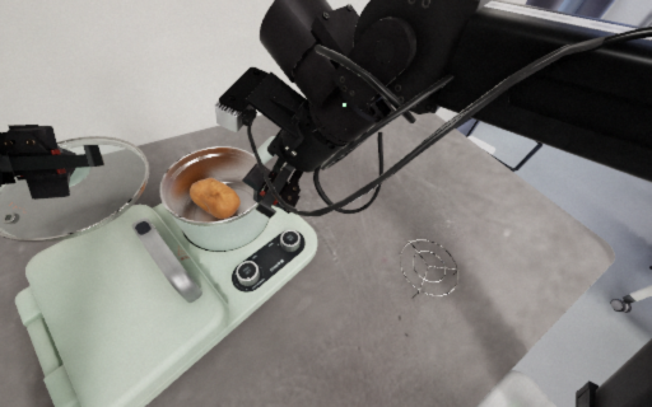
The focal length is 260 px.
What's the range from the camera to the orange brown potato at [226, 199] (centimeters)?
approximately 42.9 cm

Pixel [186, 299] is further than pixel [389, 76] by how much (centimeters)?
approximately 17.9 cm

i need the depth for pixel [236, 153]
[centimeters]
approximately 45.7 cm

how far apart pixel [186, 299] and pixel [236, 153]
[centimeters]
approximately 24.6 cm

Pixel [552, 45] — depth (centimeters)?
approximately 11.3 cm

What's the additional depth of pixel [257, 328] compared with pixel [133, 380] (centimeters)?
approximately 12.5 cm

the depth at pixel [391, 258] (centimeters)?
approximately 51.5 cm

